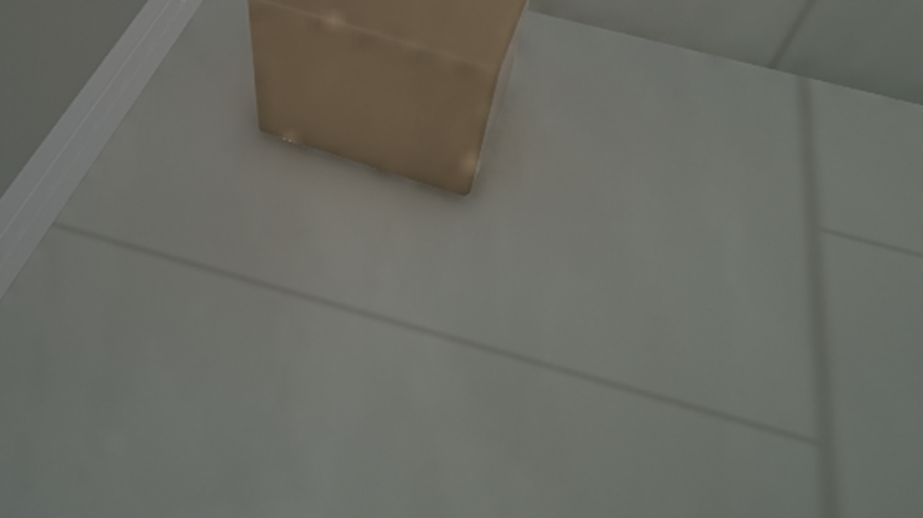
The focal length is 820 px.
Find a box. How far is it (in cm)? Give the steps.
Position in the image: (418, 86)
Opposite edges: (249, 13), (508, 85)
Apparent size = √((508 − 249)² + (85 − 13)²) = 269 px
Physical size ≈ 12.2 cm
Distance from the camera = focal length × physical size / apparent size = 820 × 12.2 / 269 = 37.2 cm
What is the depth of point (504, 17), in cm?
36.5
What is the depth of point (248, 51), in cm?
47.1
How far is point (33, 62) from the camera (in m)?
0.44
